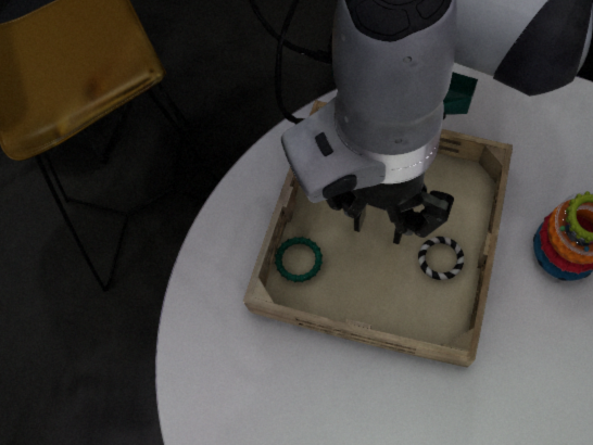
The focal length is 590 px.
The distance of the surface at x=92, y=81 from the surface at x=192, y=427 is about 907 millimeters.
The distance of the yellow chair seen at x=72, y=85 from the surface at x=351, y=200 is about 965 millimeters.
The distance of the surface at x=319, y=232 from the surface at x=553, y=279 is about 319 millimeters.
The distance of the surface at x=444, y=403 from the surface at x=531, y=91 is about 422 millimeters.
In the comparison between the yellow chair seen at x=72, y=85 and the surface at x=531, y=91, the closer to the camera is the surface at x=531, y=91.
